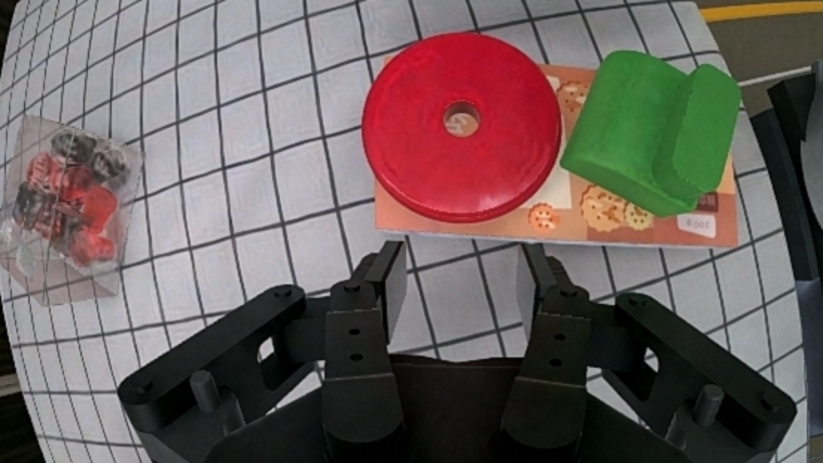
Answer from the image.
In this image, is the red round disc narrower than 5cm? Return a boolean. False
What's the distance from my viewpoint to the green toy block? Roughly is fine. 18cm
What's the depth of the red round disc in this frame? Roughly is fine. 20cm
